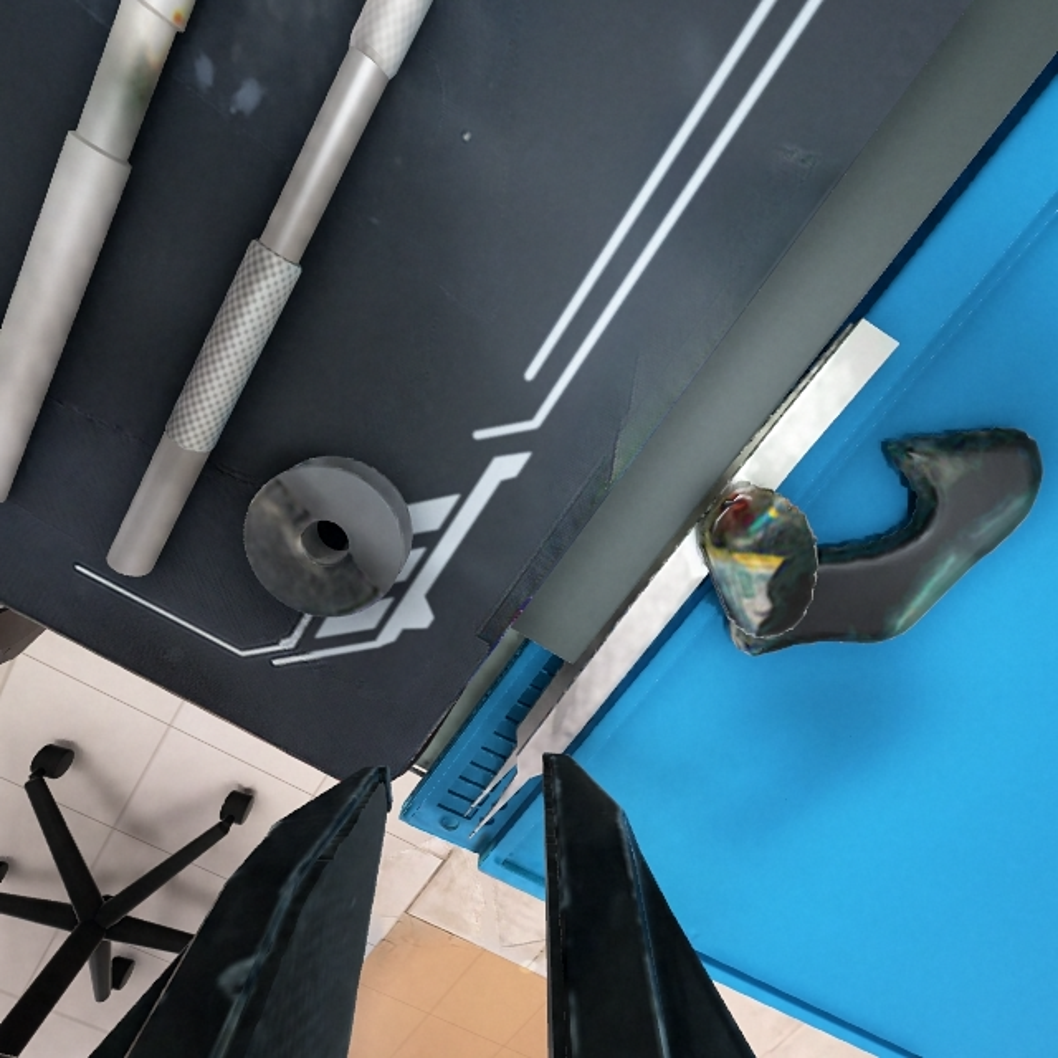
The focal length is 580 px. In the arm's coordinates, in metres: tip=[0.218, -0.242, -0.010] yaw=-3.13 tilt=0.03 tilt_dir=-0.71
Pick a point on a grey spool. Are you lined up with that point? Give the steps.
Grey spool: pixel (278, 518)
Where the gripper would land: (490, 624)
Error right in the picture ≈ -0.038 m
Error up in the picture ≈ 0.026 m
Picture right, in the arm's axes = (cos(yaw), sin(yaw)) = (cos(-3.13), sin(-3.13)) = (-1.000, -0.012)
Picture up, in the arm's axes = (-sin(yaw), cos(yaw)) = (0.012, -1.000)
Move = error right · picture right + error up · picture up = -0.038 · (-1.000, -0.012) + 0.026 · (0.012, -1.000) = (0.038, -0.026) m
Target = tip + move = (0.218, -0.242) + (0.038, -0.026) = (0.256, -0.268) m
Distance to move = √(0.038² + (-0.026)²) = 0.046 m
Lined up (within 0.02 m)? 0.046 ≥ 0.02, so no
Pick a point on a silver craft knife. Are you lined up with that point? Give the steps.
Silver craft knife: pixel (258, 316)
Where the gripper would land: (490, 624)
Error right in the picture ≈ -0.037 m
Error up in the picture ≈ 0.060 m
Picture right, in the arm's axes = (cos(yaw), sin(yaw)) = (cos(-3.13), sin(-3.13)) = (-1.000, -0.012)
Picture up, in the arm's axes = (-sin(yaw), cos(yaw)) = (0.012, -1.000)
Move = error right · picture right + error up · picture up = -0.037 · (-1.000, -0.012) + 0.060 · (0.012, -1.000) = (0.038, -0.060) m
Target = tip + move = (0.218, -0.242) + (0.038, -0.060) = (0.256, -0.302) m
Distance to move = √(0.038² + (-0.060)²) = 0.071 m
Lined up (within 0.02 m)? 0.071 ≥ 0.02, so no
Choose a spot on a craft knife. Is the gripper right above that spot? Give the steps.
Craft knife: pixel (65, 233)
Where the gripper would land: (490, 624)
Error right in the picture ≈ -0.065 m
Error up in the picture ≈ 0.073 m
Picture right, in the arm's axes = (cos(yaw), sin(yaw)) = (cos(-3.13), sin(-3.13)) = (-1.000, -0.012)
Picture up, in the arm's axes = (-sin(yaw), cos(yaw)) = (0.012, -1.000)
Move = error right · picture right + error up · picture up = -0.065 · (-1.000, -0.012) + 0.073 · (0.012, -1.000) = (0.066, -0.072) m
Target = tip + move = (0.218, -0.242) + (0.066, -0.072) = (0.284, -0.314) m
Distance to move = √(0.066² + (-0.072)²) = 0.098 m
Lined up (within 0.02 m)? 0.098 ≥ 0.02, so no
